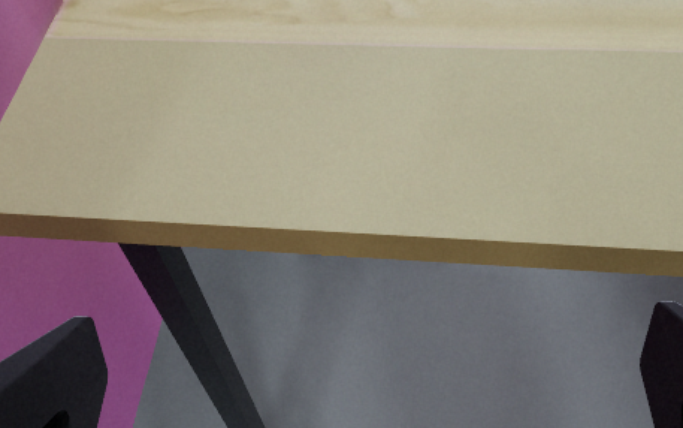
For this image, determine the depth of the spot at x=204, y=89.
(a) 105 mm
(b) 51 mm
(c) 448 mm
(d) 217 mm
c

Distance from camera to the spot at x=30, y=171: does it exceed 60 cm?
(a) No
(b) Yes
a

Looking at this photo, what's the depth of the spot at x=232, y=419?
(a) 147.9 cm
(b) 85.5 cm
b

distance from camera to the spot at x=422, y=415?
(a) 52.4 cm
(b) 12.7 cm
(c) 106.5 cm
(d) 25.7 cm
c

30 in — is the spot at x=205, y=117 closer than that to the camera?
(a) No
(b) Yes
b

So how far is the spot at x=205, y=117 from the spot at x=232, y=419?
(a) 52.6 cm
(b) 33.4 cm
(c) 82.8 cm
a

